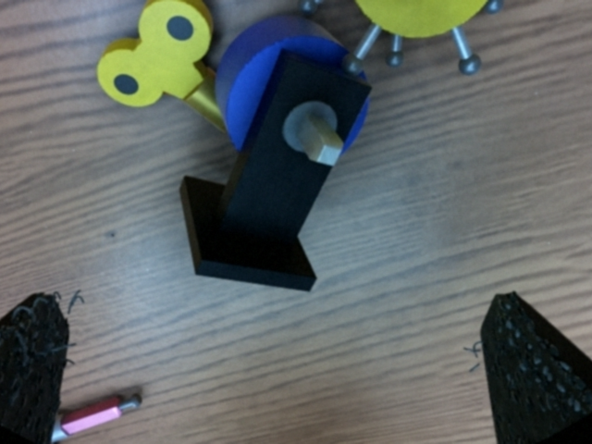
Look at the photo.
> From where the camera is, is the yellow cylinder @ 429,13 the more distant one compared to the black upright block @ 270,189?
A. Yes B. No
B
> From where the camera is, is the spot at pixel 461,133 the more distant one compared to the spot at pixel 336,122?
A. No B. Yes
B
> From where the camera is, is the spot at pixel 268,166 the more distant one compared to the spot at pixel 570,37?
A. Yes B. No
B
